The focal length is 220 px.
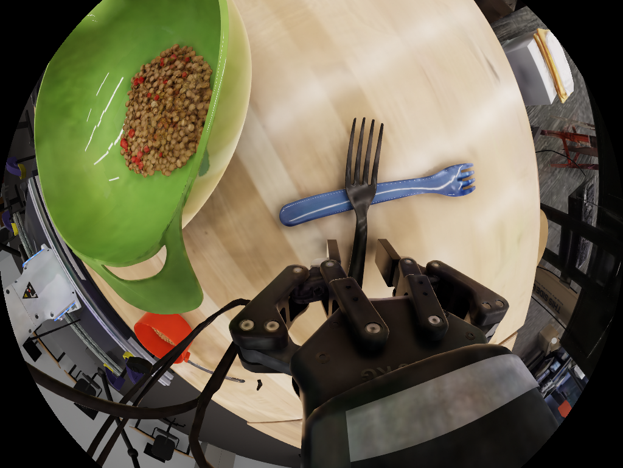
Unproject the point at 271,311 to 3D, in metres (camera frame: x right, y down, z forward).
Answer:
(-0.017, 0.032, 0.085)

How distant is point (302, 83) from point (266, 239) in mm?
125

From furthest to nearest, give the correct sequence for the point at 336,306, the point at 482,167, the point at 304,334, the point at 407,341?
the point at 304,334 > the point at 482,167 > the point at 336,306 > the point at 407,341

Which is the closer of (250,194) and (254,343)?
(254,343)

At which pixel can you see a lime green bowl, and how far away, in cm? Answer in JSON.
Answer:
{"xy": [77, 189], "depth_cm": 10.0}

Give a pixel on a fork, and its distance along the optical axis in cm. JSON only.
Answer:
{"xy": [365, 195], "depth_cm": 15.2}

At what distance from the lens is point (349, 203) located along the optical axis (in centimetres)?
15.7

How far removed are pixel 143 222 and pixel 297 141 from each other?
130 millimetres

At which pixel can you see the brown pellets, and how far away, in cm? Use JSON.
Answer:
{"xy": [185, 106], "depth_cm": 12.0}

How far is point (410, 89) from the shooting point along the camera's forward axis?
128mm

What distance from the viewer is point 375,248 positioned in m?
0.177

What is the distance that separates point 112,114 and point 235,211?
0.512 ft

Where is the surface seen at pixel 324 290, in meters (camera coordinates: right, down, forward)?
(0.008, 0.033, 0.122)

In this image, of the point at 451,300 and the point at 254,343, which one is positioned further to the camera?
the point at 451,300

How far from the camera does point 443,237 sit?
0.173 m

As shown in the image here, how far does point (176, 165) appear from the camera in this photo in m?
0.140

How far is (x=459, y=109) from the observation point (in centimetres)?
13.0

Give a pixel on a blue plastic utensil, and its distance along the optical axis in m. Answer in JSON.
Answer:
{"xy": [448, 186], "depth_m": 0.144}

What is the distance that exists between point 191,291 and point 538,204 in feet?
1.133

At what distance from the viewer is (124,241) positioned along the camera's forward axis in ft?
0.364

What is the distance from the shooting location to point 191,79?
0.111m
